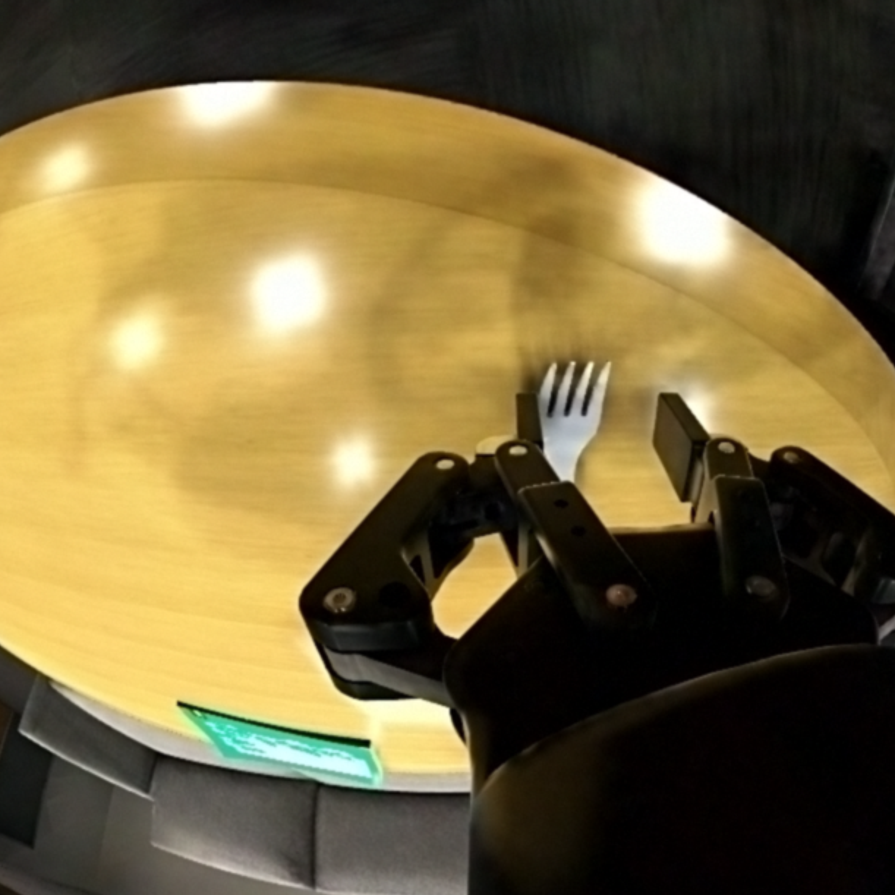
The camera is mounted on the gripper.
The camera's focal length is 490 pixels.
Operator: Measured only along the gripper's pointing direction, how far away from the fingertips is pixel (281, 709)? [cm] Number only.
Robot: 5.9
Operator: Measured only along the gripper's pointing direction, how far away from the fingertips is pixel (276, 655)? [cm] Number only.
Robot: 3.7
Operator: Measured only along the gripper's pointing direction, how far away from the fingertips is pixel (305, 473)? [cm] Number only.
Robot: 0.7
